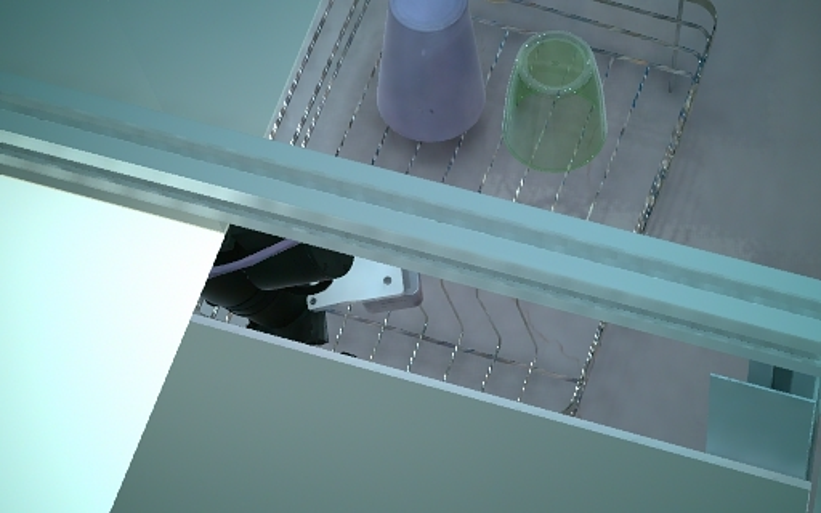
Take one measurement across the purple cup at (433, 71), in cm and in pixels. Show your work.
Real size: about 7.9 cm
Edge pixels: (380, 71), (480, 71)
Apparent size = 480 - 380 = 100 px
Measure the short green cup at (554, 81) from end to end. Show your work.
Real size: about 11.5 cm
Edge pixels: (554, 30), (554, 172)
Apparent size = 172 - 30 = 142 px
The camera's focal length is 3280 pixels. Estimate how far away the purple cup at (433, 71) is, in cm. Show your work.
Depth = focal length * real size / apparent size = 3280 * 7.9 / 100 = 259.1 cm
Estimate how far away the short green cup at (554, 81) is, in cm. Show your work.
Depth = focal length * real size / apparent size = 3280 * 11.5 / 142 = 265.6 cm
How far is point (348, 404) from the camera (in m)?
1.50
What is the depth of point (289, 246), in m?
2.10
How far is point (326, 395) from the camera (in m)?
1.50
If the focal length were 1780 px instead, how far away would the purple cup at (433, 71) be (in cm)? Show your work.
Depth = focal length * real size / apparent size = 1780 * 7.9 / 100 = 140.6 cm
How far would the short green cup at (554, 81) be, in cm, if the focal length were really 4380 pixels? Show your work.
Depth = focal length * real size / apparent size = 4380 * 11.5 / 142 = 354.7 cm
